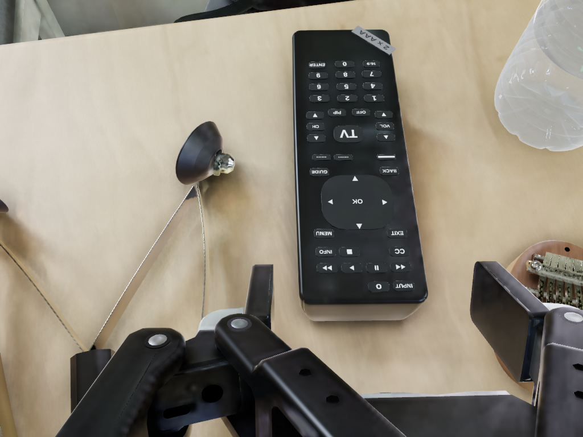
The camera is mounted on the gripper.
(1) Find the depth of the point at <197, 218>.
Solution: 253 mm
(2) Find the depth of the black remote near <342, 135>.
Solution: 242 mm
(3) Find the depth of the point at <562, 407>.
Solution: 82 mm
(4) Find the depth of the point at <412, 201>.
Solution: 227 mm
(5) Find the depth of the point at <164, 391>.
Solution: 109 mm
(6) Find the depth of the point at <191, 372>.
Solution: 110 mm
